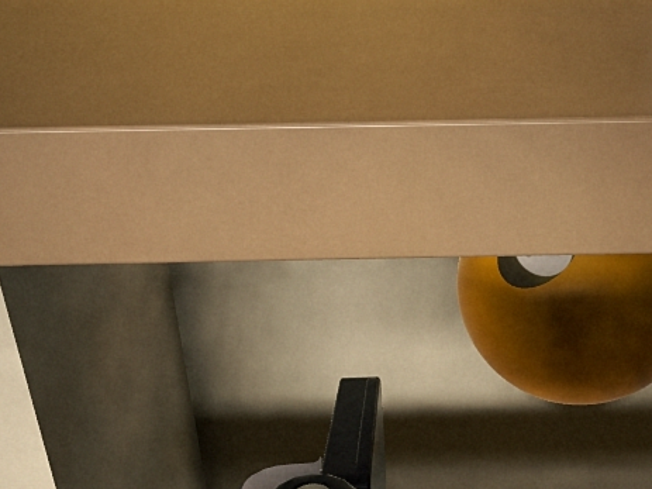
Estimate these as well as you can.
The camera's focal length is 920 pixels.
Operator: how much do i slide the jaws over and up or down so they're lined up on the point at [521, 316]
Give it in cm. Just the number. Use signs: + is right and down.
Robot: [-0.7, -0.3]
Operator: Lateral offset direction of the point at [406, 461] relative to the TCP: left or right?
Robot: left
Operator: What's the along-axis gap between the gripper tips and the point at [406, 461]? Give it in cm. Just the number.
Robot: 10.4
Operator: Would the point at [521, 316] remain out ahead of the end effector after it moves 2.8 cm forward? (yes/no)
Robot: yes
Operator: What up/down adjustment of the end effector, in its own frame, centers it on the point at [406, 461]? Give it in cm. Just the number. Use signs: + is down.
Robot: 6.8
